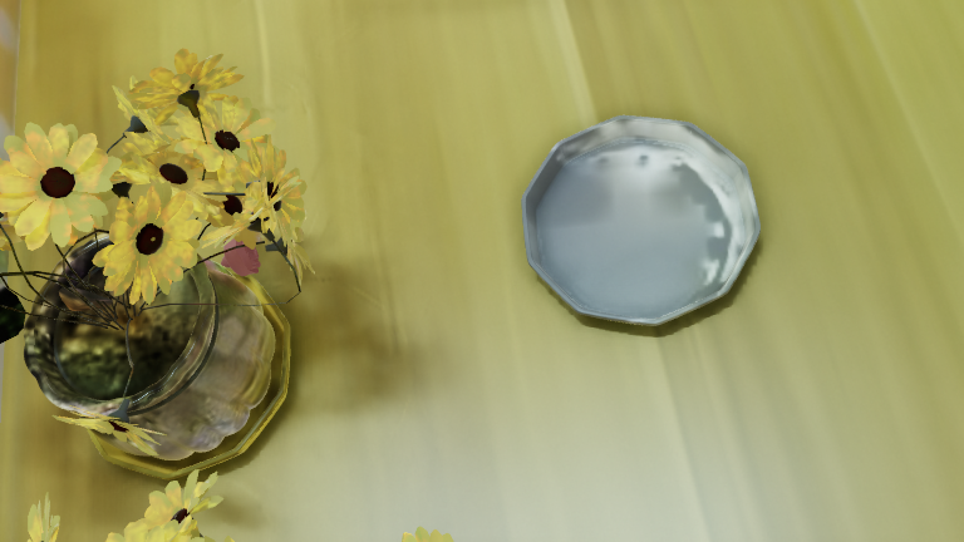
1. What's the minimum gripper opening that fits around the blue saucer located at 650,202? Measure in centimeters.
approximately 11.1 centimetres
